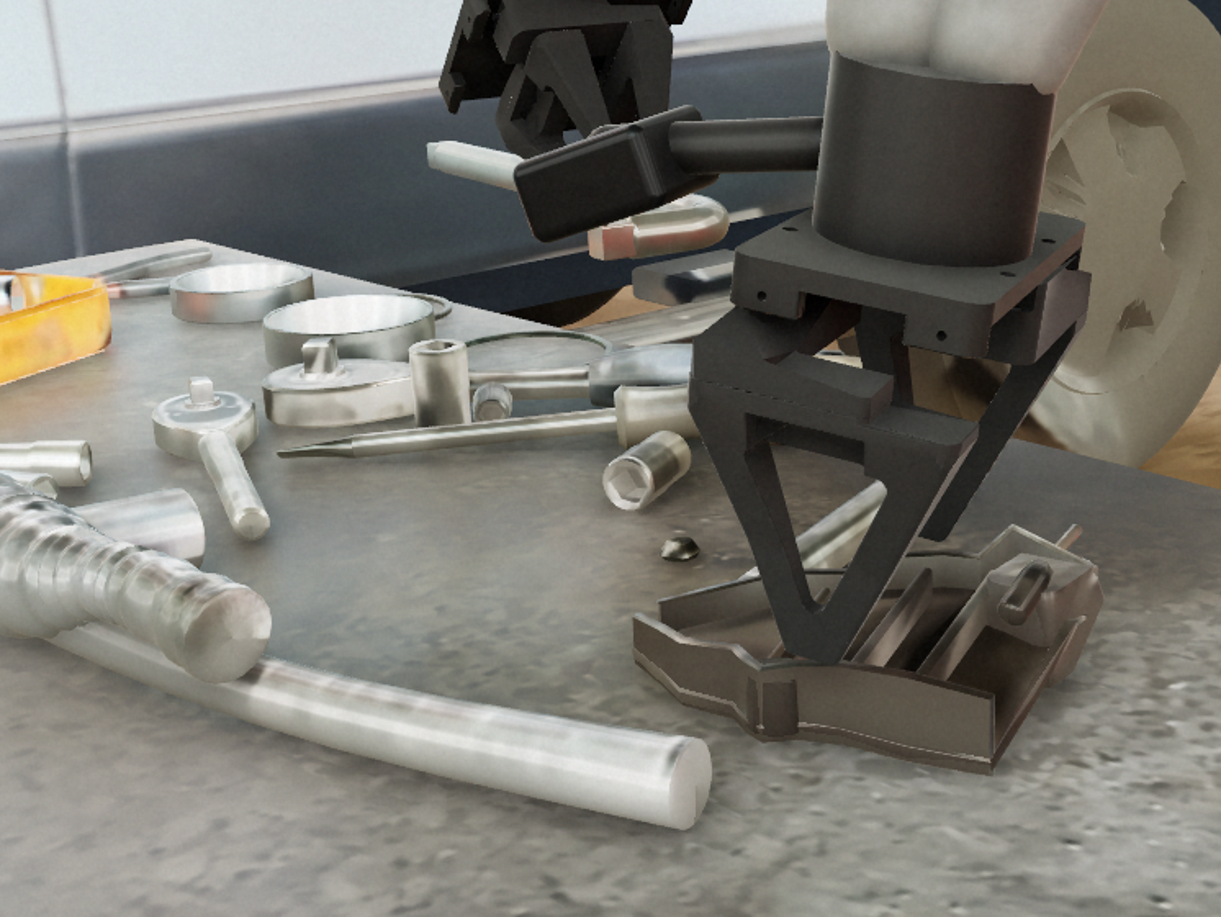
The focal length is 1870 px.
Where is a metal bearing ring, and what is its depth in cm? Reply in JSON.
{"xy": [236, 285], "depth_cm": 103.2}
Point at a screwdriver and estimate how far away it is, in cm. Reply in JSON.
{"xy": [665, 408], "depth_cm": 73.3}
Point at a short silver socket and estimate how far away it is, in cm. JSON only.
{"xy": [663, 449], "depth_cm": 68.8}
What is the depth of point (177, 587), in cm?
49.5
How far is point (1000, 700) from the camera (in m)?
0.496
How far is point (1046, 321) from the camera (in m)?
0.490
